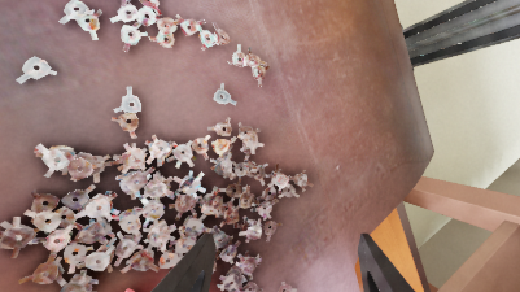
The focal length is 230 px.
How should I move — left/right, up/down — so the gripper aims at the spot at (226, 251)? Round it.
0.04 metres to the left / 0.03 metres down
To aim at the spot at (171, 160), where should the TCP go, across and up or down? Round it.
0.07 metres to the left / 0.02 metres up
